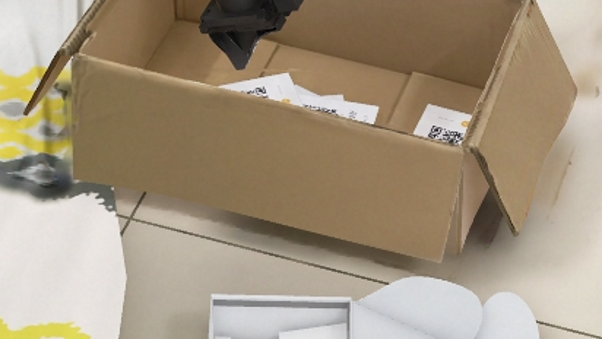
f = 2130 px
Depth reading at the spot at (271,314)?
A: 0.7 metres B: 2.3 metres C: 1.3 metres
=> B
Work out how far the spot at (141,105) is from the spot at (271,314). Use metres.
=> 0.3 metres.
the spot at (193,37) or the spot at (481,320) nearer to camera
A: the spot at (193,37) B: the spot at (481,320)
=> B
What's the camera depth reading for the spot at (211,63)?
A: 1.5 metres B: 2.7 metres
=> B
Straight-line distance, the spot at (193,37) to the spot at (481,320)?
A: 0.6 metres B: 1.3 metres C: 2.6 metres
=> A
